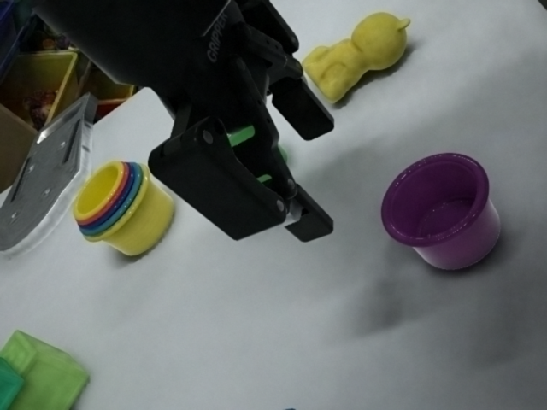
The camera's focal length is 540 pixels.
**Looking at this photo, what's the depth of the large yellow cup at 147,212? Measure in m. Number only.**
0.486

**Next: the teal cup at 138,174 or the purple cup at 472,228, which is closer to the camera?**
purple cup

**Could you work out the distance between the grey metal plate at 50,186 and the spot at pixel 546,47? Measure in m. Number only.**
0.590

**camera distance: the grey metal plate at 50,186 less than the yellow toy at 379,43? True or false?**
False.

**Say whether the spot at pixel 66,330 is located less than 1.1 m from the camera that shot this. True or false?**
True.

